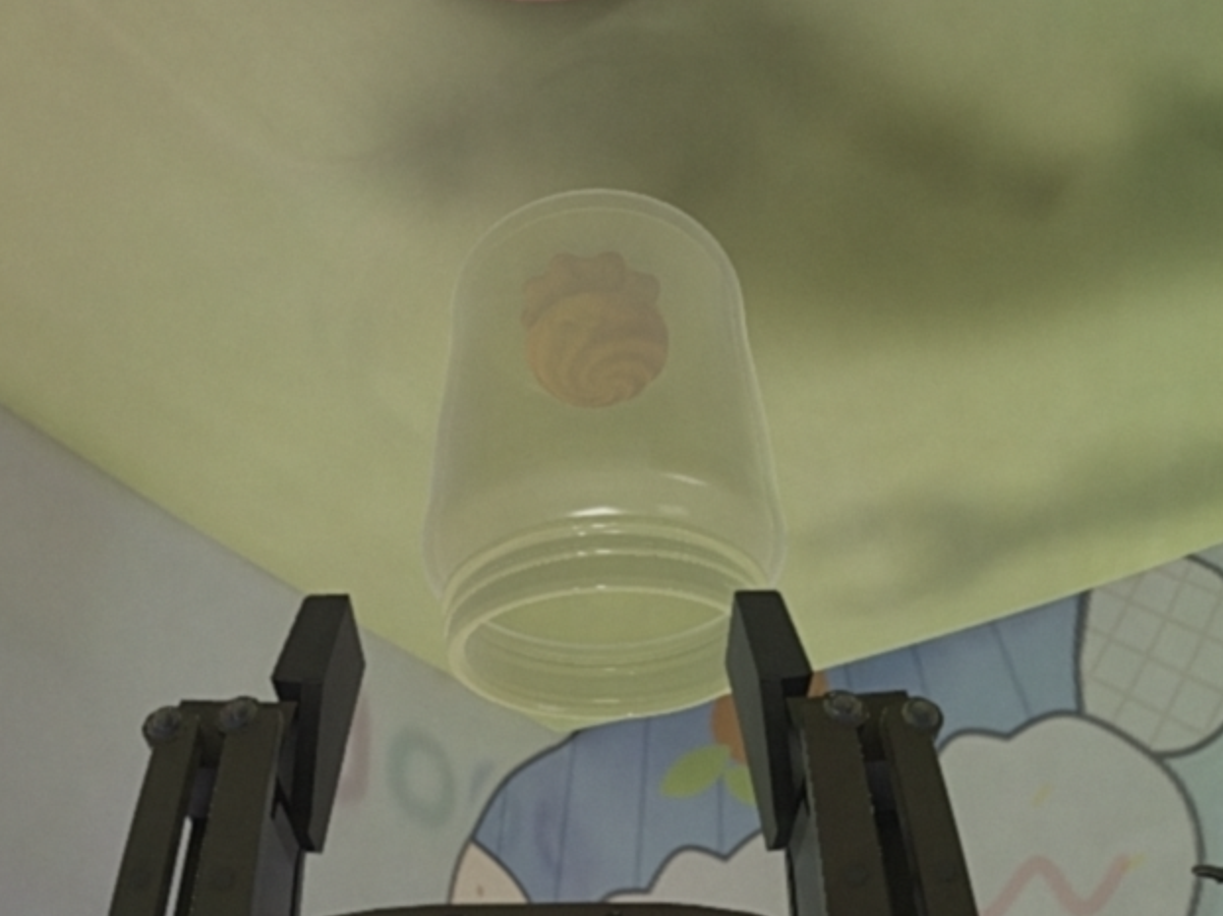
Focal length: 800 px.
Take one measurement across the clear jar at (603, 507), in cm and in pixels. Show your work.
Actual span ≈ 13.7 cm
Edge pixels: (603, 189), (603, 719)
Span in pixels = 719 − 189 = 530 px
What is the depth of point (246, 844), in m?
0.079
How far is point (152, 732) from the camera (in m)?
0.091
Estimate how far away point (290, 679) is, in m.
0.104
